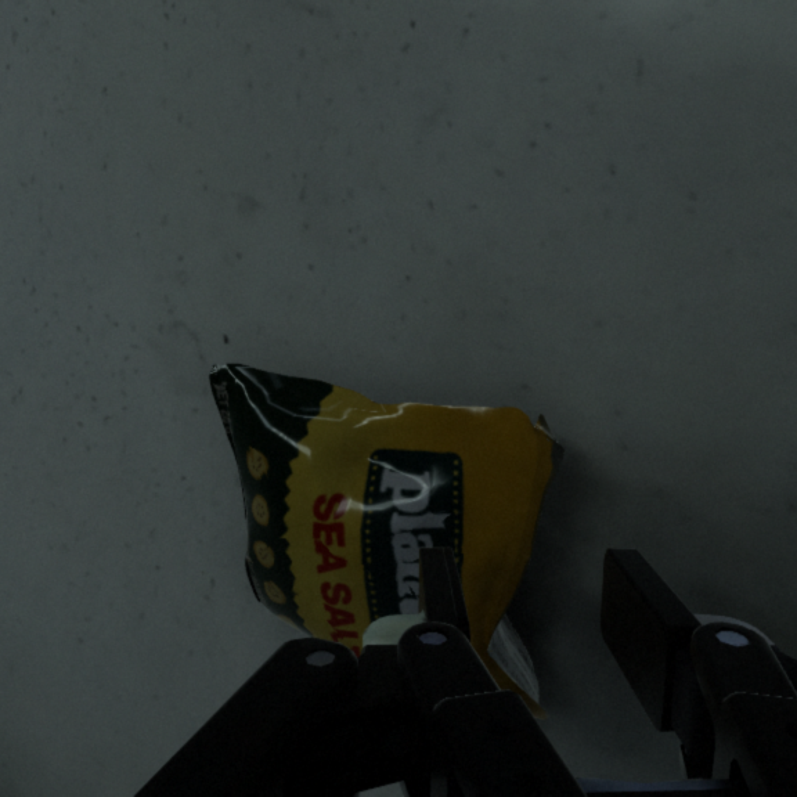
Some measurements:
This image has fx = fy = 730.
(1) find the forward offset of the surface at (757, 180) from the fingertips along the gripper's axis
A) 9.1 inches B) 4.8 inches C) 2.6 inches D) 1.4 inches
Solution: C) 2.6 inches
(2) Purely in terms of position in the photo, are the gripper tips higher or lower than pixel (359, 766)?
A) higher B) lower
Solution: A) higher
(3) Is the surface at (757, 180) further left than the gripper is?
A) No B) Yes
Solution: A) No
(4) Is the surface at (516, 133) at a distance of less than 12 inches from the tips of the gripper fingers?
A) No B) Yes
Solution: B) Yes
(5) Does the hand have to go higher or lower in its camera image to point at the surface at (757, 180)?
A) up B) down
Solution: A) up
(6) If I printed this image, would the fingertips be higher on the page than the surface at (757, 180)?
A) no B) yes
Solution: A) no
